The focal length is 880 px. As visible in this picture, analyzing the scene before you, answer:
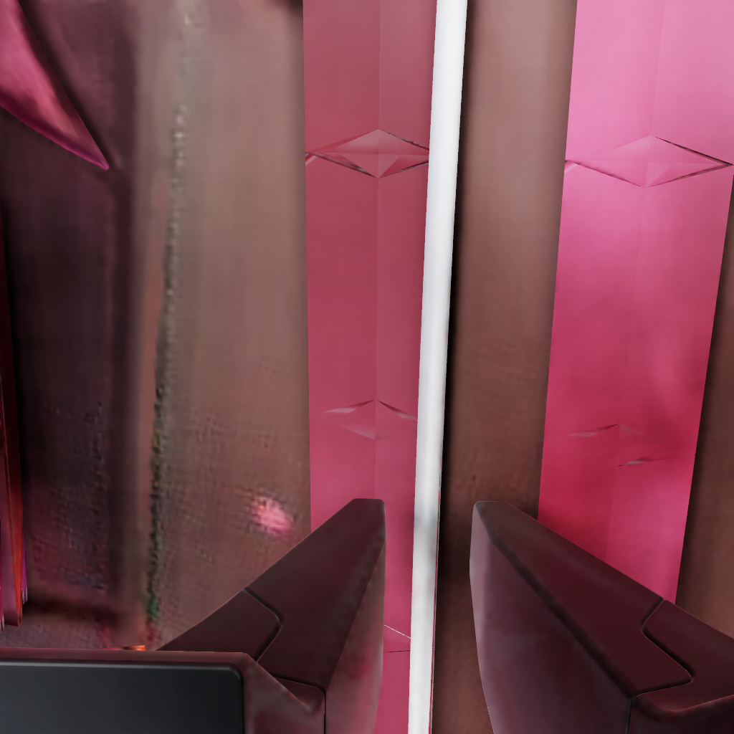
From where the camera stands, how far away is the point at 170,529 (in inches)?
5.40

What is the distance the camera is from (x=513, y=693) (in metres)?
0.087

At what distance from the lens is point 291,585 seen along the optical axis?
78 millimetres

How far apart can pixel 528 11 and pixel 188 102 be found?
0.147 feet

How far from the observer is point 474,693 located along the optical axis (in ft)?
0.434

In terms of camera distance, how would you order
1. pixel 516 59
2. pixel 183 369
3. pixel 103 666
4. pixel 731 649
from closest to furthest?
pixel 103 666 < pixel 731 649 < pixel 516 59 < pixel 183 369

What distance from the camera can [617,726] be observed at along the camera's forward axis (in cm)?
6.2

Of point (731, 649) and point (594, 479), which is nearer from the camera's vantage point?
point (731, 649)

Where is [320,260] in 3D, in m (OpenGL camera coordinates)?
(-0.006, 0.014, -0.114)

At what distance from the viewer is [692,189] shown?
100 millimetres

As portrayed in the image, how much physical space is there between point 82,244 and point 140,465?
0.035 m

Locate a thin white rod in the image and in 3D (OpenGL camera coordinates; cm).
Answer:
[433,388], at (0.9, -0.3, -11.4)

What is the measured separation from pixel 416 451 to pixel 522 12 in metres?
0.057

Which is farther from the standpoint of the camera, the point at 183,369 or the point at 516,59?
the point at 183,369

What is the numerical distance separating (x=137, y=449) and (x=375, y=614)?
59 millimetres

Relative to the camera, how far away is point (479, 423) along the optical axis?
11.9 centimetres

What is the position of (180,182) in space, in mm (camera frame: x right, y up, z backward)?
(-25, 25, -119)

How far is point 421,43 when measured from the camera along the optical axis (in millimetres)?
103
